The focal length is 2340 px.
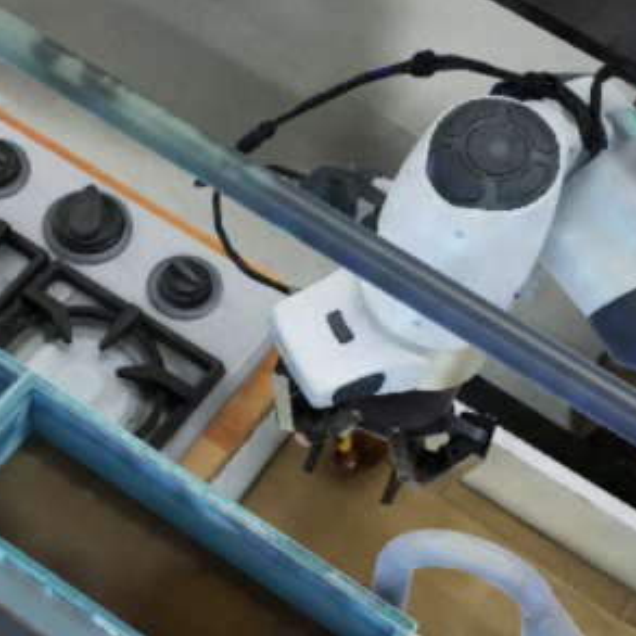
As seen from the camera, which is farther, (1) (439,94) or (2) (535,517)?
(1) (439,94)

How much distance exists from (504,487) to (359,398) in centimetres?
21.8

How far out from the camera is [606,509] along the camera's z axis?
1.50 m

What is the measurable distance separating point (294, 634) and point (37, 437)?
18.8cm

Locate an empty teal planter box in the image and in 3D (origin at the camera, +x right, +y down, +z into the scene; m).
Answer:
(81, 519), at (-0.132, 0.113, 1.312)

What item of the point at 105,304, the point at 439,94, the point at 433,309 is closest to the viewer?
the point at 433,309

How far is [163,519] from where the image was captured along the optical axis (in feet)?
4.32

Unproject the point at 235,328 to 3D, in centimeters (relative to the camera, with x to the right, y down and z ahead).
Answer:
(-5.4, 0.7, 152.3)

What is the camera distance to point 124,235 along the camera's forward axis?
1.55 m

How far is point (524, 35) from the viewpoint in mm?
2429

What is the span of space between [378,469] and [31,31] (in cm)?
63.0

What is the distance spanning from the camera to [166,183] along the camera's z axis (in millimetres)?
2300

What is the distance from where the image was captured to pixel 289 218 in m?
0.98

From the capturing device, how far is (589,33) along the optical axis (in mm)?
1504

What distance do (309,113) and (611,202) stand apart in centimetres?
112.1

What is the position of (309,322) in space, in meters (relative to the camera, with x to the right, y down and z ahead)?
(-0.005, 0.002, 1.312)

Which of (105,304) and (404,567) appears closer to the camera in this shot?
(404,567)

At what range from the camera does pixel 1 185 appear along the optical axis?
1565 millimetres
